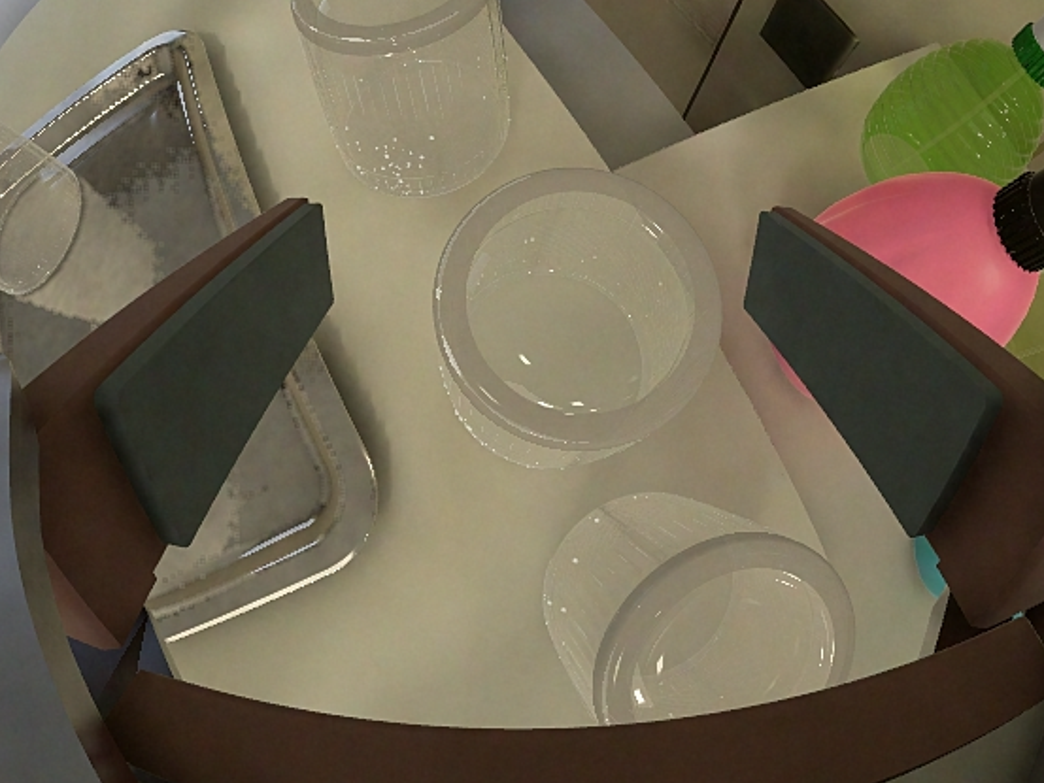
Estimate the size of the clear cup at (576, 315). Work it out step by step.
True size ≈ 6.9 cm
Edge pixels: (540, 171), (611, 454)
Size in pixels = √((611 - 540)² + (454 - 171)²) = 292 px
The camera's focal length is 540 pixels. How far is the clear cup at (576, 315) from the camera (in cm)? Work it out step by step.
Depth = focal length · true size / size in pixels = 540 · 6.9 / 292 = 12.8 cm
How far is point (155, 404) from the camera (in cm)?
4.3
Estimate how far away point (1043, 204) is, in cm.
9.3
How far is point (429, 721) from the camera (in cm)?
17.5
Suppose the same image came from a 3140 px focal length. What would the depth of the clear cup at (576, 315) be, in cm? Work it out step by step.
Depth = focal length · true size / size in pixels = 3140 · 6.9 / 292 = 74.2 cm
